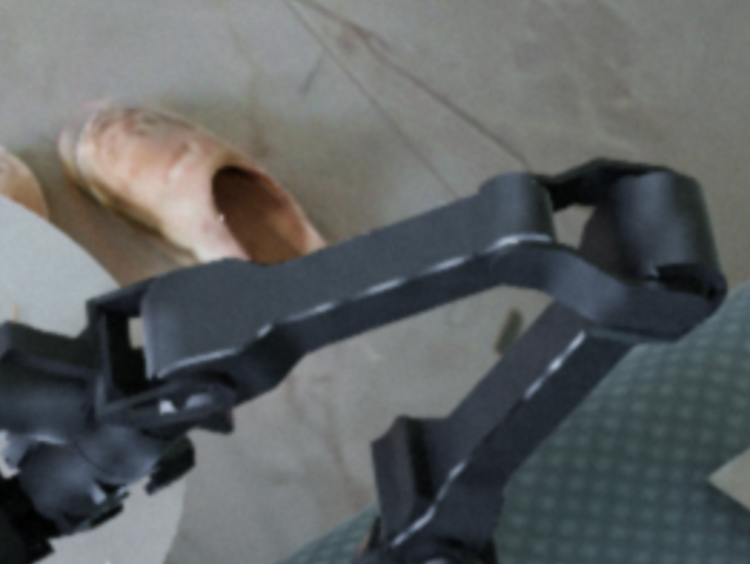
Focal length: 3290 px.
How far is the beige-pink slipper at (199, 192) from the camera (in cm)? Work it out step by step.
True size ~ 10.2 cm
Endpoints: (163, 251), (229, 146)
Size in the image = sqrt((229 - 163)**2 + (251 - 146)**2) = 124 px
Distance from the camera = focal length * true size / size in the image = 3290 * 10.2 / 124 = 270.6 cm
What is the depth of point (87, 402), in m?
1.760
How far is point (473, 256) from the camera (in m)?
1.689
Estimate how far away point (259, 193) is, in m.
2.710
